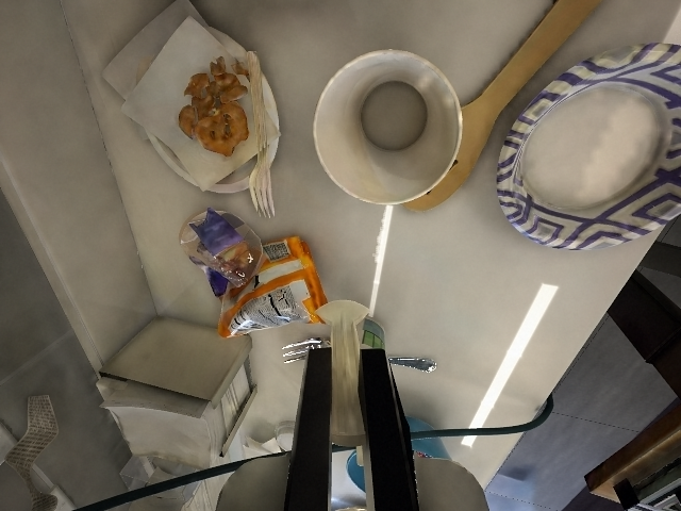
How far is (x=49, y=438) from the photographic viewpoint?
0.32 meters

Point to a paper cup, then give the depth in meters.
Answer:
[366,93], 0.263 meters

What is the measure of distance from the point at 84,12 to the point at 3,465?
47.4cm

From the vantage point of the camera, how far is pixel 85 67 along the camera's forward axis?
32.1 centimetres

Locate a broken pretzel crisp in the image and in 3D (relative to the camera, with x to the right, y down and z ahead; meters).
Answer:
(208, 104), at (-0.129, -0.147, 0.300)

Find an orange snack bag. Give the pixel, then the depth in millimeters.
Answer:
(295, 290), 343 millimeters

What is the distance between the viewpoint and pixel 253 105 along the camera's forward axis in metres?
0.29

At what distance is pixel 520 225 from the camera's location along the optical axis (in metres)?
0.27

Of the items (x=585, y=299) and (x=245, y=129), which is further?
(x=585, y=299)

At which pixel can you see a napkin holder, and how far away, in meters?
(170,361), 0.427 meters

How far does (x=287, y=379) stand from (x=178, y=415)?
6.56 inches

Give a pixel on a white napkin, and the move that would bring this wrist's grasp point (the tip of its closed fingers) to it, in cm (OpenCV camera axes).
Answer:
(163,79), offset (-16.4, -19.3, 19.6)

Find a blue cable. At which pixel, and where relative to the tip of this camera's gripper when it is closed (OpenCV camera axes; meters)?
(135, 494), offset (-0.188, 0.183, 0.194)

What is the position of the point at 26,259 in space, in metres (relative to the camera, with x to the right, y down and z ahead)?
(-0.325, 0.004, 0.319)

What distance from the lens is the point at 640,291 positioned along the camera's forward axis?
2.159ft

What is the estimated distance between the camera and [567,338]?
361mm

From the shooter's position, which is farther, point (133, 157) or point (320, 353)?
point (133, 157)

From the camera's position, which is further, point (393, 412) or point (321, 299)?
point (321, 299)

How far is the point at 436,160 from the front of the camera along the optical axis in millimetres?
211

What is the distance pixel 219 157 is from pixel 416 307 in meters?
0.28

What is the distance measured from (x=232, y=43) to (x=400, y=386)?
1.530 ft

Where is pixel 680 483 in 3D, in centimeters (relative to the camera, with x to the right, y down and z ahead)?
(56.0, 37.6, 50.8)

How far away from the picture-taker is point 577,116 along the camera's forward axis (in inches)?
9.98
